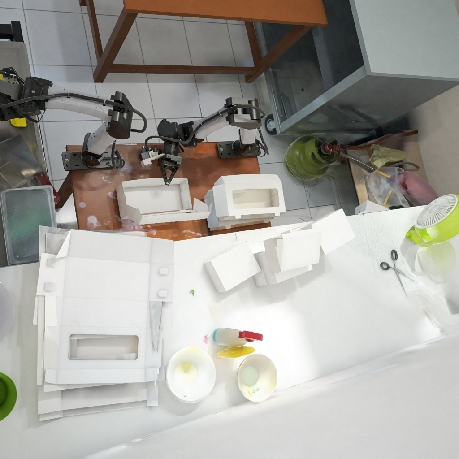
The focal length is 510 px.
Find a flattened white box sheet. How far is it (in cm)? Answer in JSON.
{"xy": [115, 278], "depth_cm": 155.6}
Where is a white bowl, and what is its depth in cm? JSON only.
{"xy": [257, 379], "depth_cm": 177.7}
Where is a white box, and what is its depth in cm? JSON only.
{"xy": [305, 246], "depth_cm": 170.9}
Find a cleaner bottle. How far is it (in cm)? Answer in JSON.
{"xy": [231, 335], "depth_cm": 164.7}
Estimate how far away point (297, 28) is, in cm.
261.8
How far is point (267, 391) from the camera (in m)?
1.74
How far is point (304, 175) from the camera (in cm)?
302.9
